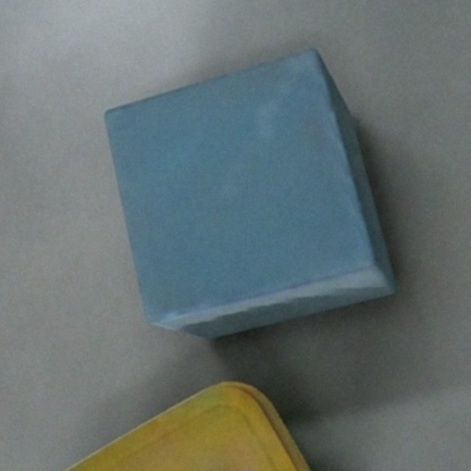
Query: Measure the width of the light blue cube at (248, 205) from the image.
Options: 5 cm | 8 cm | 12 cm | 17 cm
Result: 8 cm
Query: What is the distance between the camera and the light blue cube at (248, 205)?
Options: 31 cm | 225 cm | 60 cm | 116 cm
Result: 31 cm
